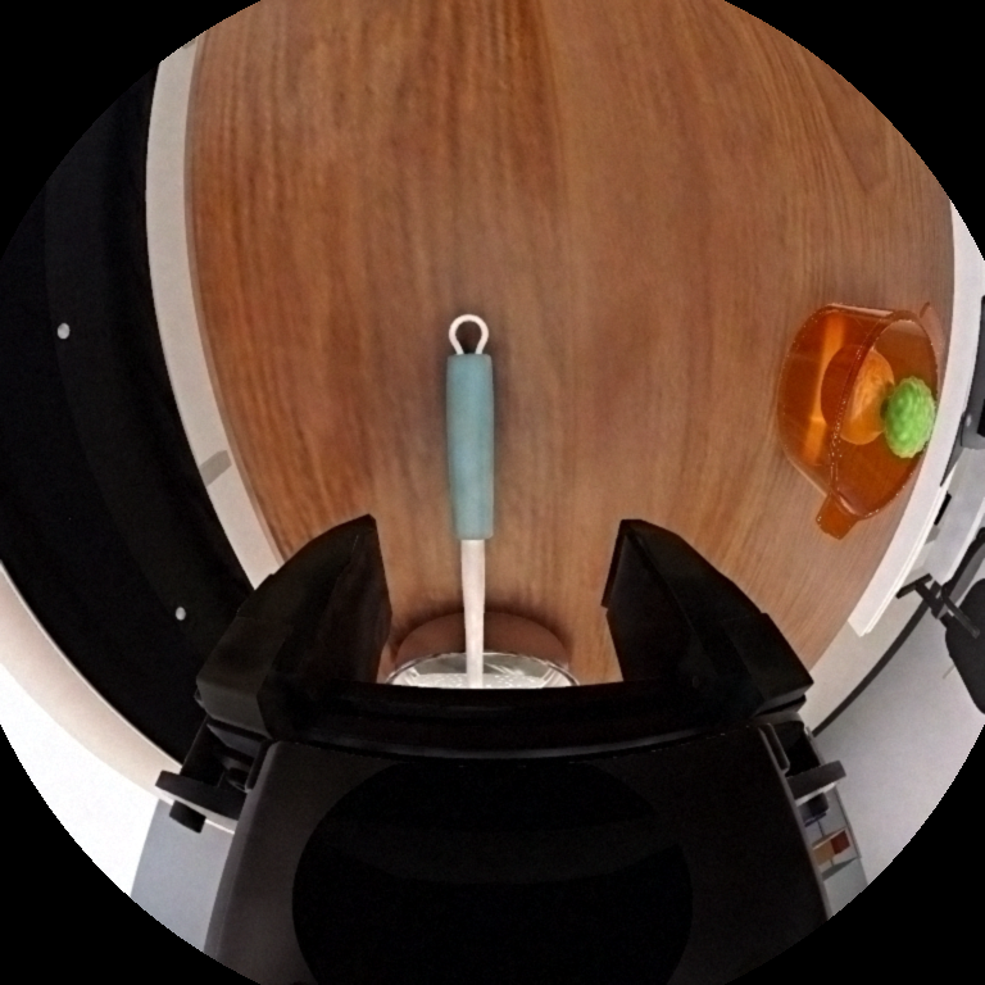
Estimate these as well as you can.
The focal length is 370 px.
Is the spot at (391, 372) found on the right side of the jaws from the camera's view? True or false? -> false
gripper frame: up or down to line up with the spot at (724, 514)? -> down
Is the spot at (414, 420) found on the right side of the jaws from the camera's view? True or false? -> false
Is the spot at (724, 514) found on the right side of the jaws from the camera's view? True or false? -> true
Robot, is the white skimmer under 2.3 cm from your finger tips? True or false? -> false
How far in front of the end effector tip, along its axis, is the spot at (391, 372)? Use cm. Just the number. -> 4.8
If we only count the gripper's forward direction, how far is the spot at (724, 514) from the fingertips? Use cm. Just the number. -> 5.3
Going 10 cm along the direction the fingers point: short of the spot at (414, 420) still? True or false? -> false
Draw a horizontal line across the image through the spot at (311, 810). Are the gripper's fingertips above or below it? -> above
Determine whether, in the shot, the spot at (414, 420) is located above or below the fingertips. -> above
